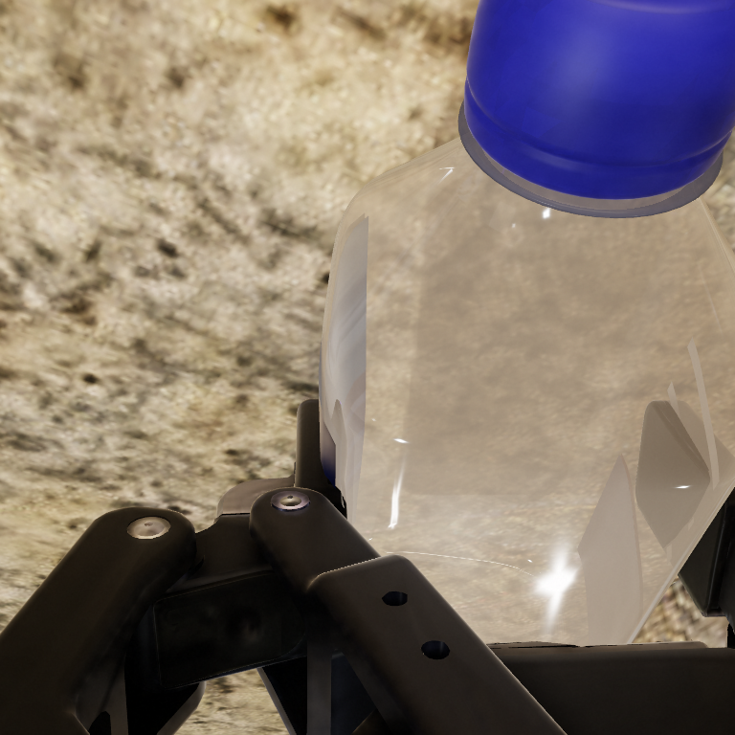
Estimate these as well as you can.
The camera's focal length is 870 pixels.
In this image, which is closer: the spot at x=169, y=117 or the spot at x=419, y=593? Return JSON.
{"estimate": "spot at x=419, y=593"}
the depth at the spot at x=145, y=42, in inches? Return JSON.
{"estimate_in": 5.7}
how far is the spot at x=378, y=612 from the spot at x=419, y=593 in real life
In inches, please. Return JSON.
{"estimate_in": 0.2}
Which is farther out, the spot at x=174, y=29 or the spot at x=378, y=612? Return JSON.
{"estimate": "spot at x=174, y=29"}
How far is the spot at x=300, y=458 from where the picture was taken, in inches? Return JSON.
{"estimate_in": 5.5}
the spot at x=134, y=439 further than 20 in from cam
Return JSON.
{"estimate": false}
